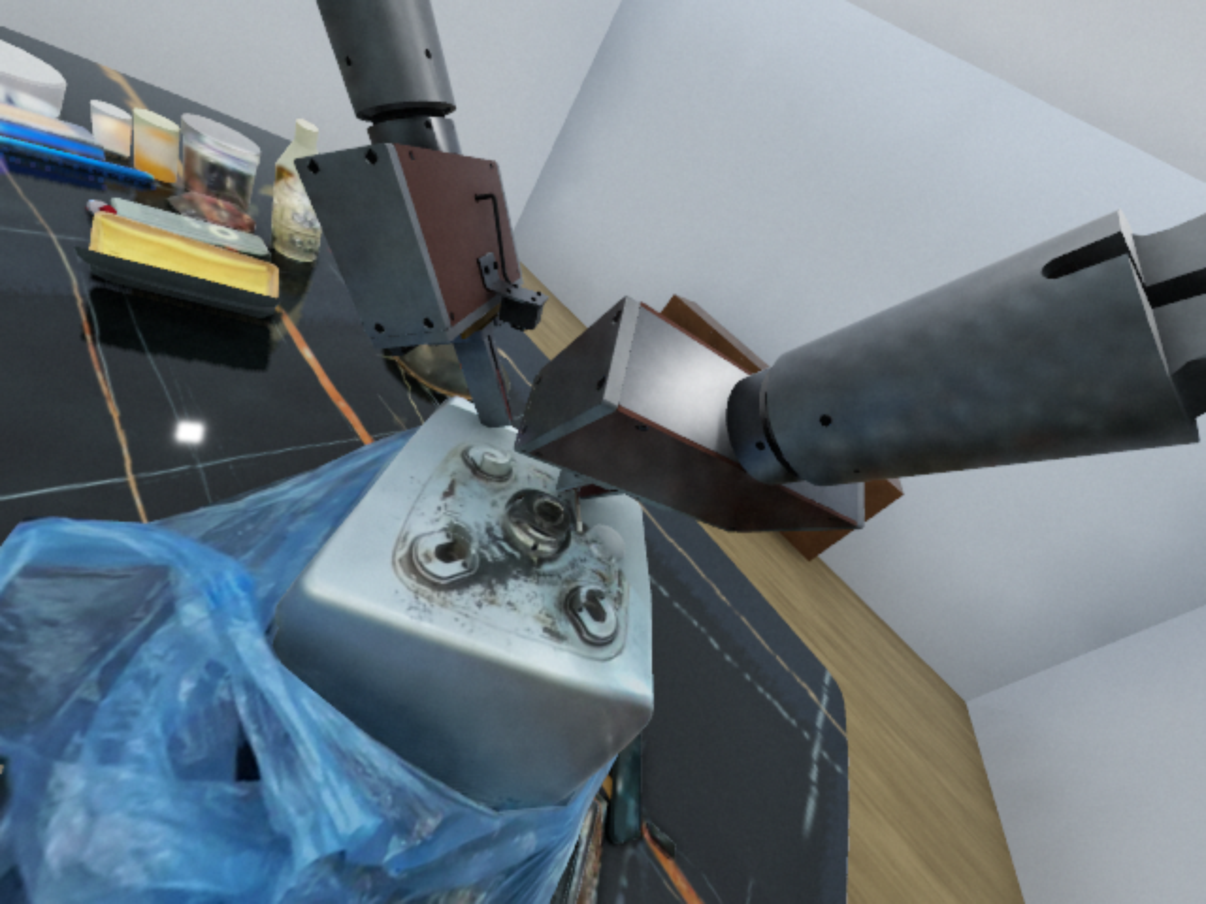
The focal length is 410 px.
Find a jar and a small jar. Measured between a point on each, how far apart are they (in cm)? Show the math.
Jar: pixel (215, 168), depth ≈ 62.9 cm
Small jar: pixel (149, 159), depth ≈ 60.5 cm
Gap across the image ≈ 7.4 cm
Depth gap = 62.9 - 60.5 = 2.4 cm
Straight-line distance = sqrt(gap across the image^2 + depth gap^2) = sqrt(7.4^2 + 2.4^2) = 7.8 cm
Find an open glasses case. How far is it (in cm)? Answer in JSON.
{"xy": [195, 262], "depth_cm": 52.8}
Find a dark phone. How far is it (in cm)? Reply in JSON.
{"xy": [630, 788], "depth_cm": 37.8}
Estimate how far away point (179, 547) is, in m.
0.209
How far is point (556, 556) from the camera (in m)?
0.261
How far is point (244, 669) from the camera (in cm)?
17.1
